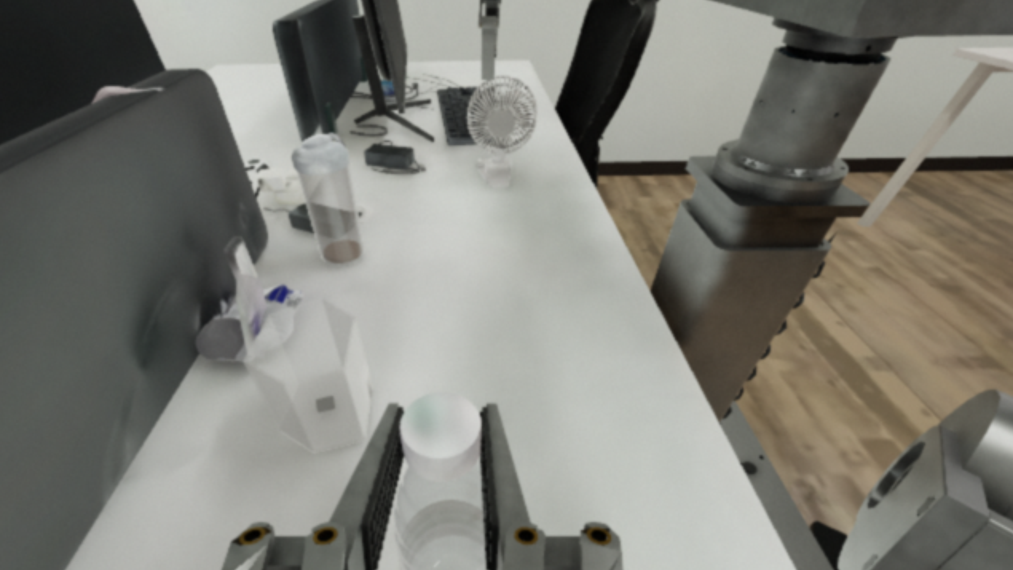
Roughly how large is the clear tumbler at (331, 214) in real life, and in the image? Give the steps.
Physical size ≈ 13.7 cm
Edge pixels: (324, 174), (341, 264)
Size in the image = √((341 - 324)² + (264 - 174)²) = 92 px
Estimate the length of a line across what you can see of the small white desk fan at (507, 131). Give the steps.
Physical size ≈ 12.6 cm
Edge pixels: (469, 131), (532, 131)
Size in the image = 532 - 469 = 63 px
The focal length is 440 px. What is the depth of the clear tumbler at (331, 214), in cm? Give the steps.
Distance = focal length × physical size / size in the image = 440 × 13.7 / 92 = 65.5 cm
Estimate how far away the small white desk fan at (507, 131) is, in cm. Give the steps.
Distance = focal length × physical size / size in the image = 440 × 12.6 / 63 = 88.0 cm
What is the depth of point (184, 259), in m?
0.50
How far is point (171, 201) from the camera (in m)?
0.48
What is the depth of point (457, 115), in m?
1.15
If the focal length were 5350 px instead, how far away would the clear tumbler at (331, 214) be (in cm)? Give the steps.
Distance = focal length × physical size / size in the image = 5350 × 13.7 / 92 = 796.7 cm
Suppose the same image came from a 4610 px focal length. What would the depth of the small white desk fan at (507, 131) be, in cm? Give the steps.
Distance = focal length × physical size / size in the image = 4610 × 12.6 / 63 = 922.0 cm
